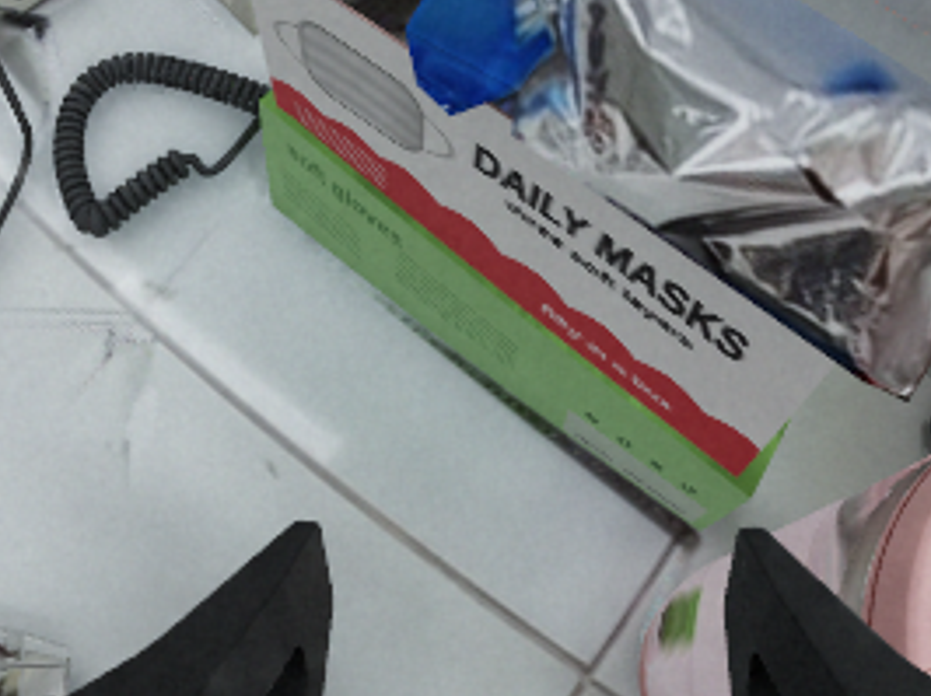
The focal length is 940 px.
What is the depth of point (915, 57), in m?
0.256
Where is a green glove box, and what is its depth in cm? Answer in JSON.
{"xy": [362, 239], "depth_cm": 35.2}
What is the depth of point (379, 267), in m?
0.359
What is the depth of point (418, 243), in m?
0.320
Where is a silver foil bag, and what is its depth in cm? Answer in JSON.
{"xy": [698, 78], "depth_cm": 19.4}
